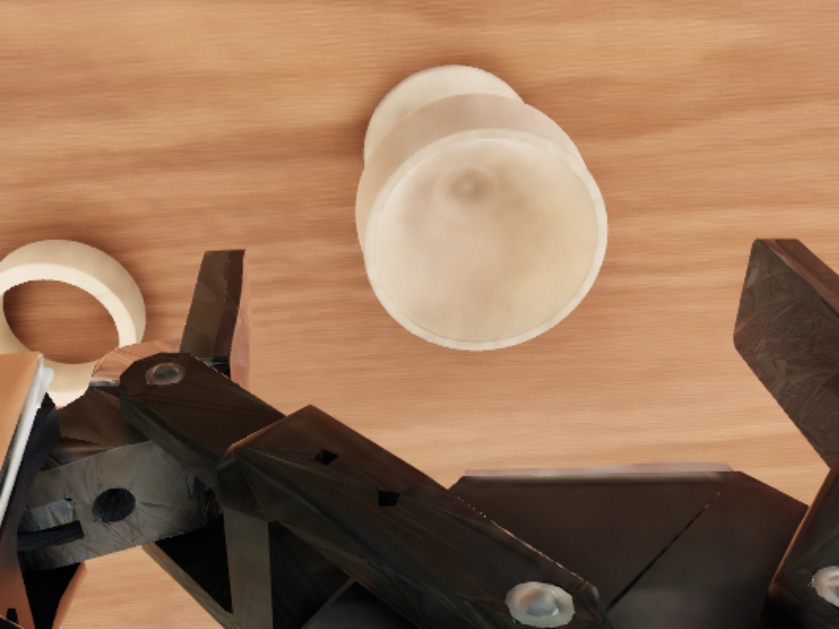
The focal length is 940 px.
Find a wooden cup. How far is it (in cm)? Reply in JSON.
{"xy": [470, 177], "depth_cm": 20.4}
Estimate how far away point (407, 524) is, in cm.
8.5
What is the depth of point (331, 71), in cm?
21.9
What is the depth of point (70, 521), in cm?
11.5
